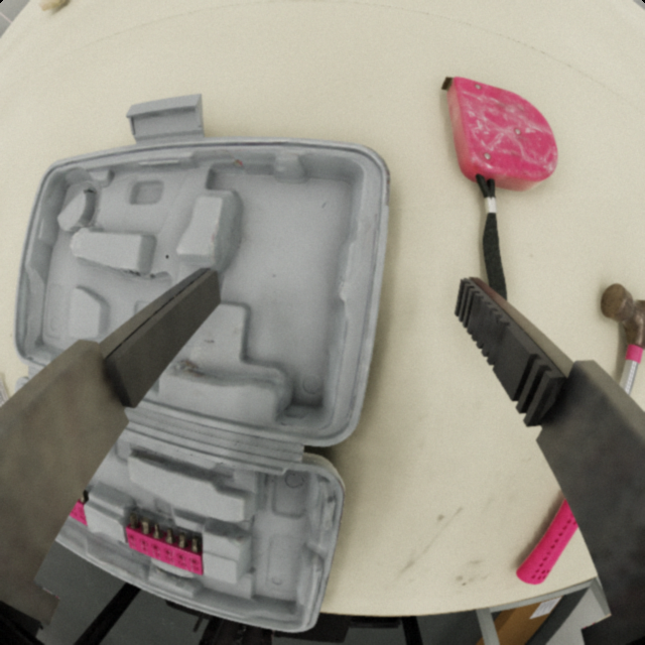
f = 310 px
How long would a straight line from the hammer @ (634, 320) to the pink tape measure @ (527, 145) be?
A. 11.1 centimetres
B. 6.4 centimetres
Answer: A
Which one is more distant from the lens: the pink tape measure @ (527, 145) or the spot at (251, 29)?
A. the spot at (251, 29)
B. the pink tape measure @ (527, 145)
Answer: A
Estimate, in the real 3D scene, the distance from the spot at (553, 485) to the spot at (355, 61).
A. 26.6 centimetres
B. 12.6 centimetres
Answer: A
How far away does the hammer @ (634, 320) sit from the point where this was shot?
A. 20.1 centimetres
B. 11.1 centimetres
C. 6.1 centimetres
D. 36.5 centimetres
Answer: B
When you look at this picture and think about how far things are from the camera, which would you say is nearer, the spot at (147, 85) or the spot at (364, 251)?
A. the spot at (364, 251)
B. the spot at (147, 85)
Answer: A
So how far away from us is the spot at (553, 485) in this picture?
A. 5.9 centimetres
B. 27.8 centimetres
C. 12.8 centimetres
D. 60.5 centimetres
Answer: C
